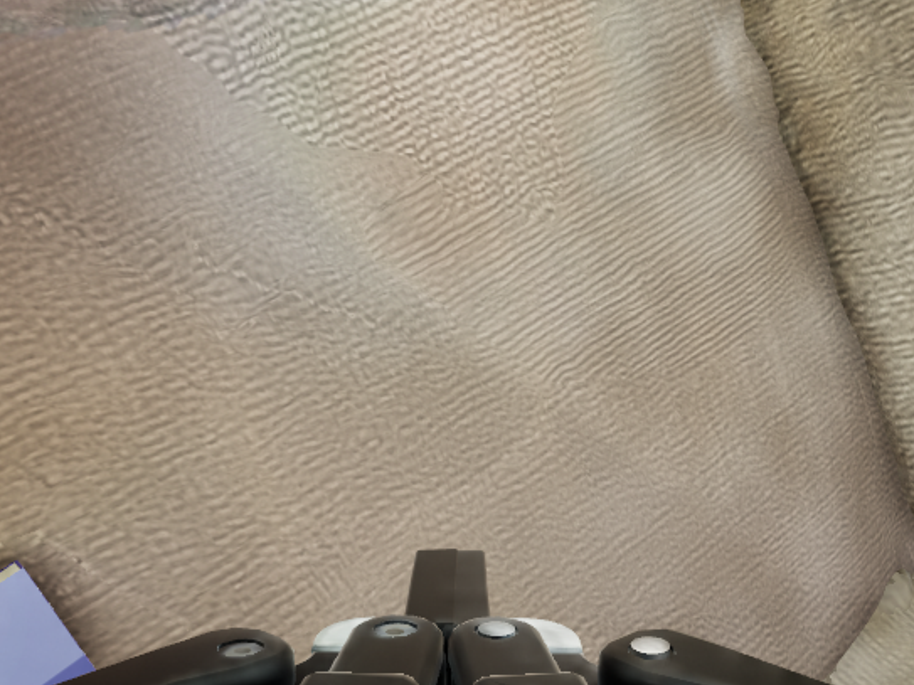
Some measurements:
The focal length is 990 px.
can u tell if point (118, 598) is left or right of gripper
Return JSON.

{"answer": "left"}

left or right of the jaws: point (202, 482)
Return JSON.

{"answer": "left"}

